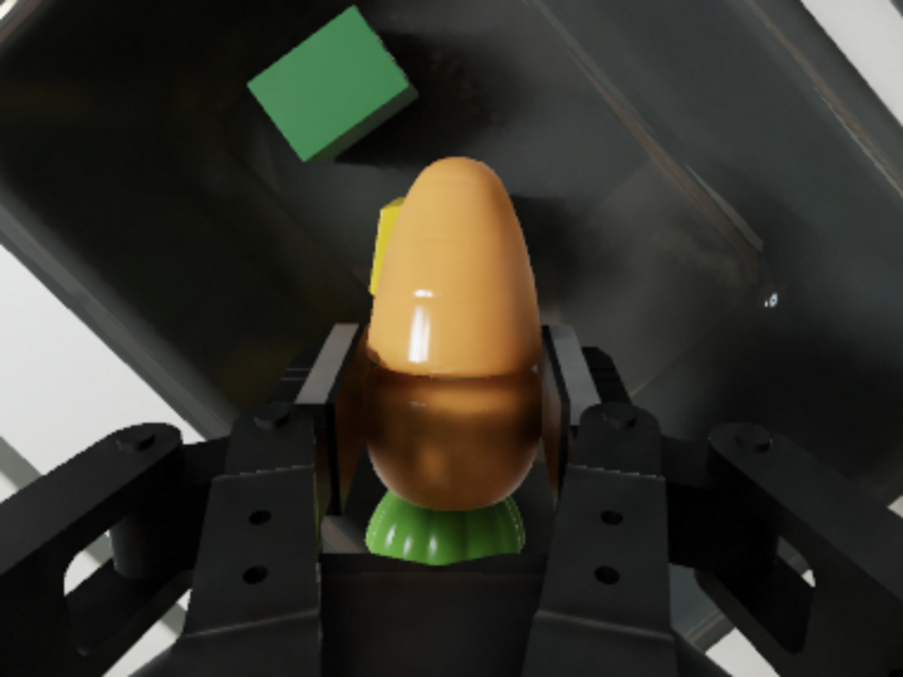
the toy carrot at column 474, row 324 length estimate ... 43 millimeters
width of the green block at column 348, row 72 ... 37 millimeters
dist the toy carrot at column 474, row 324 to the green block at column 348, row 72 ... 94 millimeters
gripper opening for the toy carrot at column 474, row 324 ... 29 millimeters
